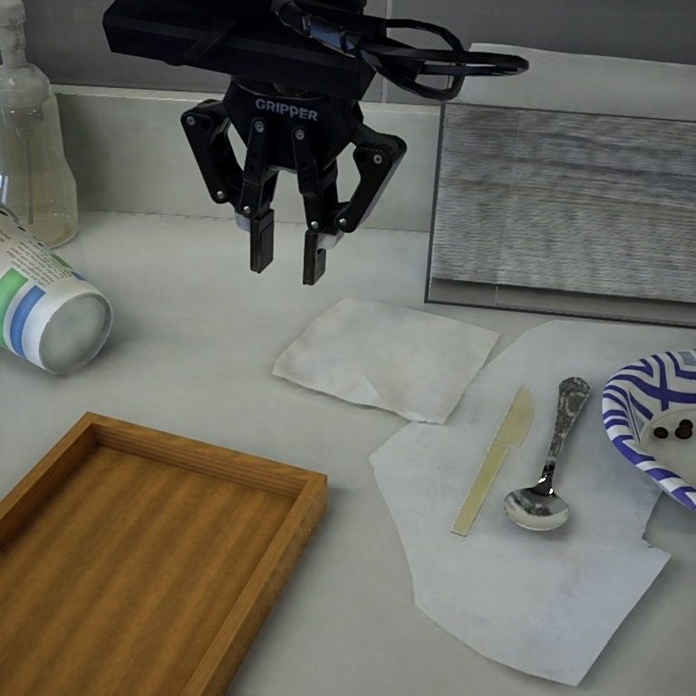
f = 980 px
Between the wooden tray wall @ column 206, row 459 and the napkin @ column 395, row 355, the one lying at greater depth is the napkin.
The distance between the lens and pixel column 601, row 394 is 64 centimeters.
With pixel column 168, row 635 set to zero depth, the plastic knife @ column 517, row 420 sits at 15 centimeters.
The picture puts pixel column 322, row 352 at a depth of 67 centimeters.
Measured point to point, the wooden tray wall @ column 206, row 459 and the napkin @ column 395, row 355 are 18 centimeters apart.
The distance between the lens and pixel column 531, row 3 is 73 centimeters.
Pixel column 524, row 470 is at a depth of 57 centimeters.
